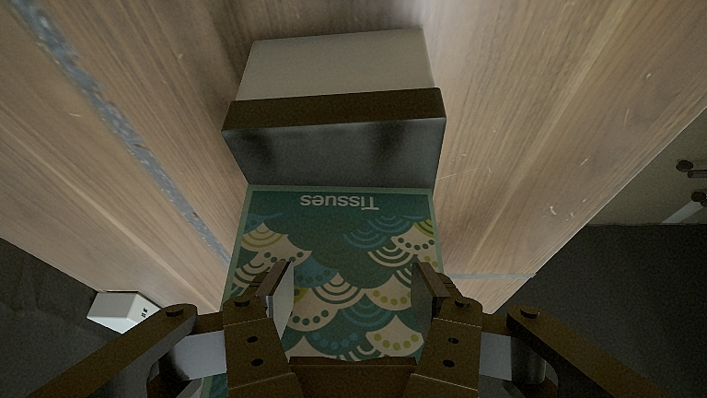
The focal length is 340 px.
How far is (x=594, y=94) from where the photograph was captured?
0.255 m

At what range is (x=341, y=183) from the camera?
0.207 meters

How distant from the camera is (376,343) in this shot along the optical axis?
15.5 centimetres

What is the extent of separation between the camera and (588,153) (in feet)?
1.011

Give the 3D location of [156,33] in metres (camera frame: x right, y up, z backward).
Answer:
(-0.126, 0.105, -0.218)

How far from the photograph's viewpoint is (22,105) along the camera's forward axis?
26.6cm

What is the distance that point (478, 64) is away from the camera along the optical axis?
0.235 meters

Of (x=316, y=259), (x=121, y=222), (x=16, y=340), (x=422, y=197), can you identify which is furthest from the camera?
(x=16, y=340)

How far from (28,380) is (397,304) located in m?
0.599

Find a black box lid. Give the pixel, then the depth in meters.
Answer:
(396, 147), 0.181 meters

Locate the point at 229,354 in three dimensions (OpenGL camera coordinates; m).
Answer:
(-0.027, -0.034, -0.074)

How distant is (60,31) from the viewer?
0.714 feet

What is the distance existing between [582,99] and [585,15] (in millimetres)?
70

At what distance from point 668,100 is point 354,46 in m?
0.245

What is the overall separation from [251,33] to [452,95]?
0.481ft

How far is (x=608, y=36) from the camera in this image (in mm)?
219

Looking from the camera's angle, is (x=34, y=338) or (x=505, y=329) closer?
(x=505, y=329)

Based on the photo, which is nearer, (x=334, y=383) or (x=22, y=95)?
(x=334, y=383)
